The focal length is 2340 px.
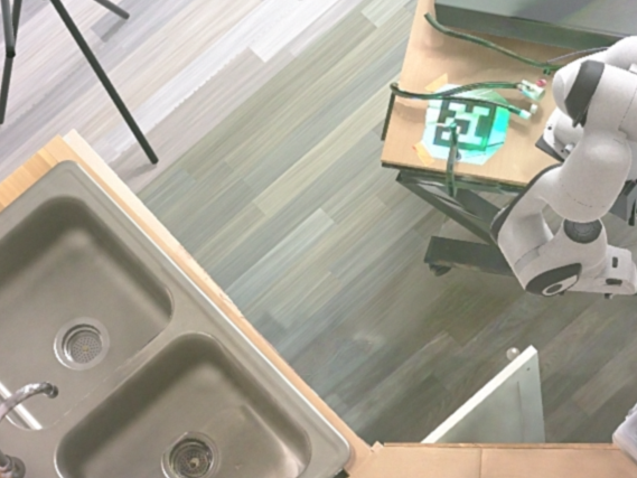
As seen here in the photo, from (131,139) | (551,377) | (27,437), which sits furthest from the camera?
(131,139)

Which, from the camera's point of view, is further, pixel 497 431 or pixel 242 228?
pixel 242 228

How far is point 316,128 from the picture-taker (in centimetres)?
574.2

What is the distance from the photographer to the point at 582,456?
14.477 ft

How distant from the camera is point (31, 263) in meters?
4.857

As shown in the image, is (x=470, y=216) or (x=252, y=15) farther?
(x=252, y=15)

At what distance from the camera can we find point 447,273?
18.235ft

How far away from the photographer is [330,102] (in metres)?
5.764

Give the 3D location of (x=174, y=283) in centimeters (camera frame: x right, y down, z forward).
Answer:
(-28.7, 8.9, 465.3)

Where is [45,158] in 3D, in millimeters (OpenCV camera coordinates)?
(-560, -165, 4791)

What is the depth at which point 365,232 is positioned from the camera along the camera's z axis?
562.2 cm

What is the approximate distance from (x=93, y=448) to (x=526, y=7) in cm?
126.5

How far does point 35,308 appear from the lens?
483.4 cm

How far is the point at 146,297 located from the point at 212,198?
92.9 cm

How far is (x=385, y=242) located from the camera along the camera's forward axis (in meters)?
5.606

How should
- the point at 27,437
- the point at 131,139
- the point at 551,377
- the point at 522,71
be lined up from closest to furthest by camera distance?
1. the point at 27,437
2. the point at 522,71
3. the point at 551,377
4. the point at 131,139

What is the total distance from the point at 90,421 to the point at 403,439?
1.051m

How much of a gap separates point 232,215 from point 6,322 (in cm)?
98.2

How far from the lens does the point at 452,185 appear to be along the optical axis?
4.791 m

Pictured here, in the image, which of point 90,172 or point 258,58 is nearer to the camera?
point 90,172

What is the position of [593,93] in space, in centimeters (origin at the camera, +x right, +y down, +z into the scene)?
(46.8, -24.7, 396.6)

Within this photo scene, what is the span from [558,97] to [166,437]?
107.0 cm

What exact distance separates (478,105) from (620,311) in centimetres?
84.7
